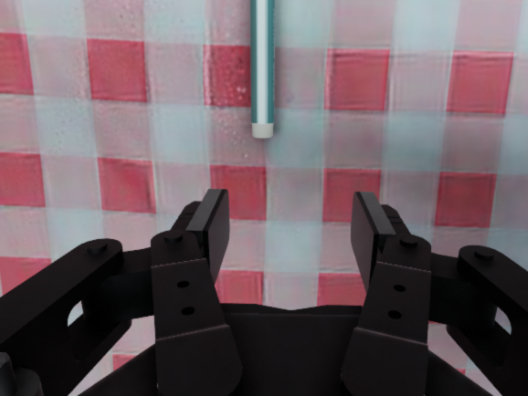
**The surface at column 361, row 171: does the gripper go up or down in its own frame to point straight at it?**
down

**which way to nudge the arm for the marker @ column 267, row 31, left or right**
left

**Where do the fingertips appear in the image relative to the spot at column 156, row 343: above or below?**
above

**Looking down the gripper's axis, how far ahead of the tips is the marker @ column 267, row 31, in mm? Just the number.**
138

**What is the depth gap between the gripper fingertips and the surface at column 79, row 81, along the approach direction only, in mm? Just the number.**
150

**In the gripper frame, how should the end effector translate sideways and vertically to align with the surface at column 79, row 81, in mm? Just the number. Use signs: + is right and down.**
-144, -32

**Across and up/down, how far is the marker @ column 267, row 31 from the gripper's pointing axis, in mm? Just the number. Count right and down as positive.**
-15, -65

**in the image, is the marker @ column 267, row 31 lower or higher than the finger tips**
higher

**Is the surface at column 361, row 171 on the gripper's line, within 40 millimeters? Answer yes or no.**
no

